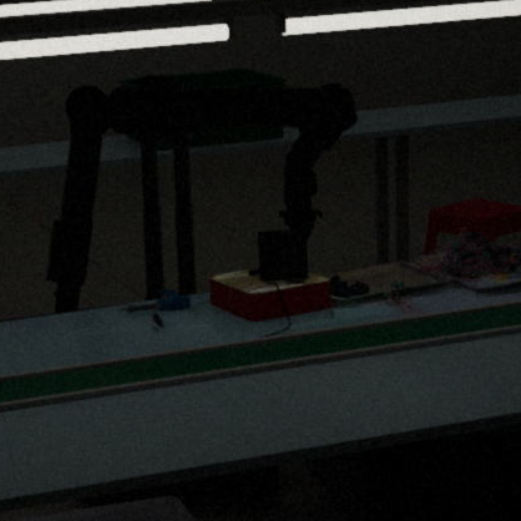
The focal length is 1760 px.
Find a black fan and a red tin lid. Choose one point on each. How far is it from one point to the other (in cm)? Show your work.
Black fan: at (291, 262), depth ≈ 438.1 cm
Red tin lid: at (242, 283), depth ≈ 438.8 cm
Gap across the image ≈ 13.2 cm
Depth gap = 438.8 − 438.1 = 0.7 cm
Total distance = √(gap across the image² + depth gap²) = √(13.2² + 0.7²) = 13.2 cm
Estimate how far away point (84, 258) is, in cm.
481.2
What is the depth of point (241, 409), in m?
3.63
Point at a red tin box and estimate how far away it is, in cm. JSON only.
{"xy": [239, 302], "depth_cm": 430.4}
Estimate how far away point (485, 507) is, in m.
4.88
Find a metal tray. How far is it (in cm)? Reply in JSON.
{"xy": [494, 286], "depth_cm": 441.3}
